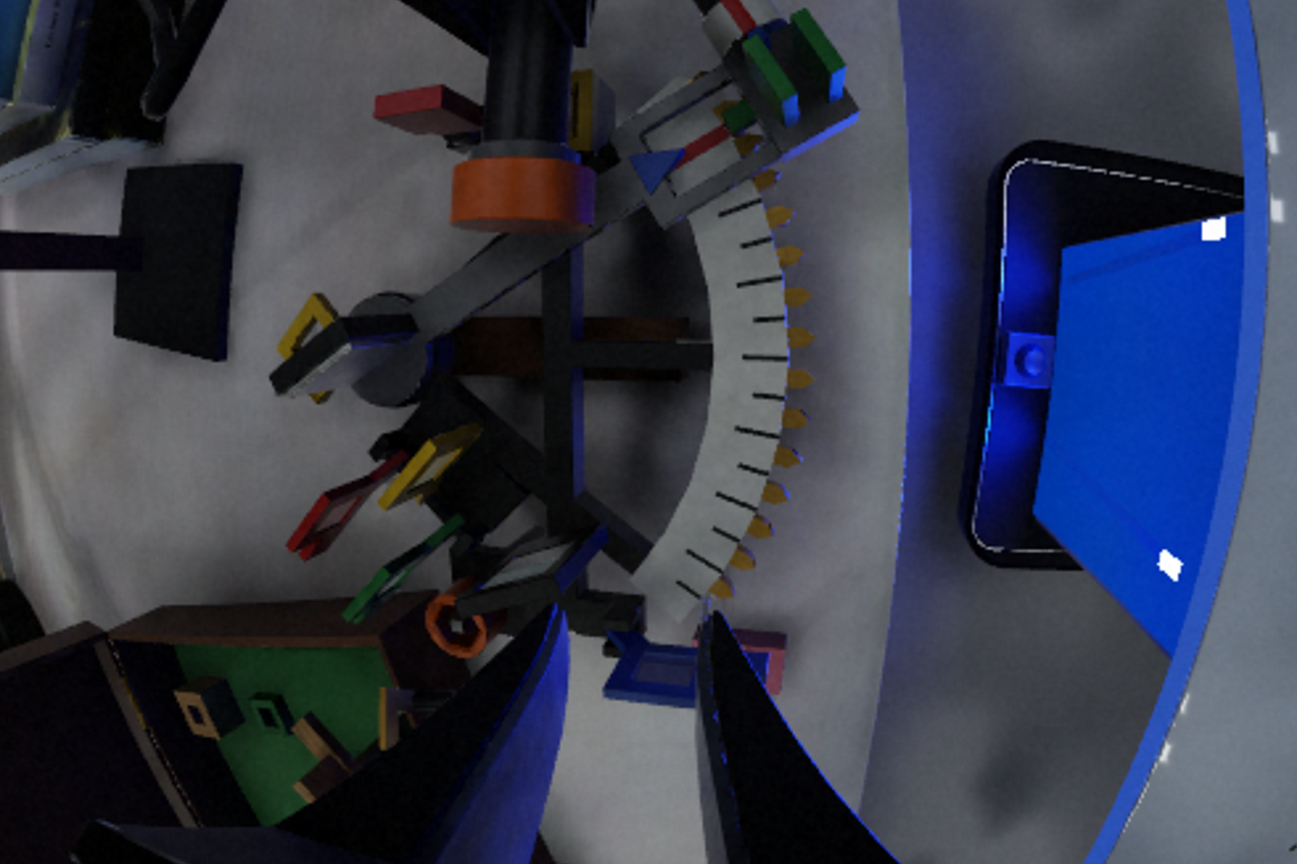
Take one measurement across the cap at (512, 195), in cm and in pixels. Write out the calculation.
True span ~ 3.1 cm
Edges: (451, 195), (593, 195)
Apparent span = 593 - 451 = 142 px
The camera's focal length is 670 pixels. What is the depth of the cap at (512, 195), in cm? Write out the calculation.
Distance from the camera = focal length * true span / apparent span = 670 * 3.1 / 142 = 14.6 cm
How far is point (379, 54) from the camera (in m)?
0.221
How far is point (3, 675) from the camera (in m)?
0.176
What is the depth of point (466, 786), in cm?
6.4
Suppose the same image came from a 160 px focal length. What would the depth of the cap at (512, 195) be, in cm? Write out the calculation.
Distance from the camera = focal length * true span / apparent span = 160 * 3.1 / 142 = 3.5 cm
